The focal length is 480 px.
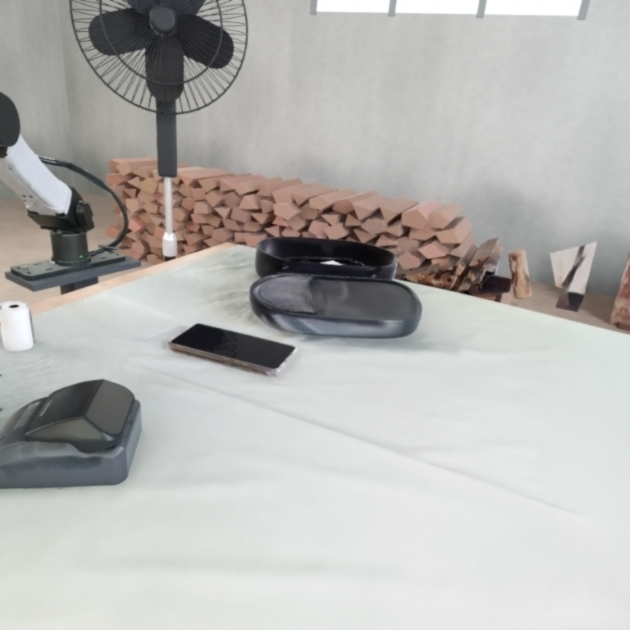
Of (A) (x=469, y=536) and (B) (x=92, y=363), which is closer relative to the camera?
(A) (x=469, y=536)

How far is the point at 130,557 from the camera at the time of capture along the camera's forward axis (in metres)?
0.366

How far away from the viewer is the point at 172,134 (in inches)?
57.20

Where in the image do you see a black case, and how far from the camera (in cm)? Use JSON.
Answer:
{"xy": [394, 307], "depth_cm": 82.7}

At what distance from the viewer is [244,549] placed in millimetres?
383

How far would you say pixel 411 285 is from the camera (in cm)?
105.0

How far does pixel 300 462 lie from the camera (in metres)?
0.484

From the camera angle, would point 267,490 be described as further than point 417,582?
Yes

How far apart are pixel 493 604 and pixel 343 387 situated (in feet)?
1.010

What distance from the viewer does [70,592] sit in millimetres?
336

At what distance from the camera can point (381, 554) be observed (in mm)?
391

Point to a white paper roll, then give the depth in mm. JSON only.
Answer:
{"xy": [16, 321], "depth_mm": 612}

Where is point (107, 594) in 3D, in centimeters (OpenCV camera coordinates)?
(-14.6, 19.6, 33.7)

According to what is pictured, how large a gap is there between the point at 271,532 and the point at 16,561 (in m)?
0.188

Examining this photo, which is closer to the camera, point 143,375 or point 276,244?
point 143,375

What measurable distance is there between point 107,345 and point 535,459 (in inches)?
22.00

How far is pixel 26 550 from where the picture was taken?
36.3cm

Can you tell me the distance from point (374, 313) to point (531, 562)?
45.3 cm

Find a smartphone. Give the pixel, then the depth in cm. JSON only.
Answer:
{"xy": [229, 344], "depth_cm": 67.4}

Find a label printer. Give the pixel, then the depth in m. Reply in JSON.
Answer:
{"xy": [31, 451], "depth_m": 0.403}

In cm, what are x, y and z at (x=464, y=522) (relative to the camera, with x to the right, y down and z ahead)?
(13.4, 18.7, 43.2)
